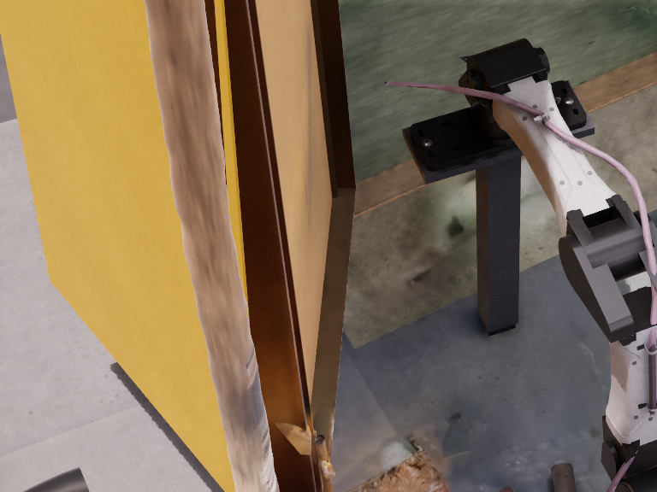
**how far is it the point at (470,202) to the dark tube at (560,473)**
0.41 m

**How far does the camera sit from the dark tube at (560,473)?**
2.30 m

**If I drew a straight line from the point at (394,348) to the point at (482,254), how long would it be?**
0.20 m

